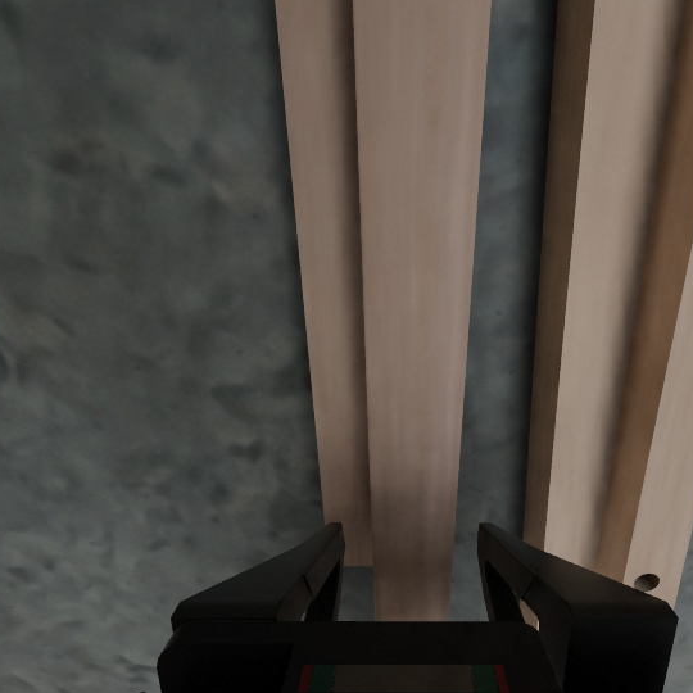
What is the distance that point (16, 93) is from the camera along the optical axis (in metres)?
0.157

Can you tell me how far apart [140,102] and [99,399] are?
11.2 centimetres

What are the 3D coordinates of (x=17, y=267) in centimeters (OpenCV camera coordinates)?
(-11.4, -2.5, 17.7)

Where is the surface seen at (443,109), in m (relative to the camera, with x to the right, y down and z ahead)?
(0.023, -0.051, 0.100)

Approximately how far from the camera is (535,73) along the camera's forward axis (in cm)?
13.5

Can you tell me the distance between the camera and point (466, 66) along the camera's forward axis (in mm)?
97

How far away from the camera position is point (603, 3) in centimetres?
10.5

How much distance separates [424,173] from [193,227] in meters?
0.092

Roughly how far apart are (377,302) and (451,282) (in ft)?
0.064

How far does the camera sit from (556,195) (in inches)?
5.26

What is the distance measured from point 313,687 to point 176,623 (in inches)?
1.29

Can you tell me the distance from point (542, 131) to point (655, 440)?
4.05 inches

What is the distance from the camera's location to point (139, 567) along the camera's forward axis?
0.732ft

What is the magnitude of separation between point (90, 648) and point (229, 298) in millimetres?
228

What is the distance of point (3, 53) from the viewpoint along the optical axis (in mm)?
154

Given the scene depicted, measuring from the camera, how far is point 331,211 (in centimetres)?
13.1

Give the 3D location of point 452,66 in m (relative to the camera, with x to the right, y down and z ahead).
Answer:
(0.025, -0.058, 0.097)

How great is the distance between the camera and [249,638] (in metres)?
0.076
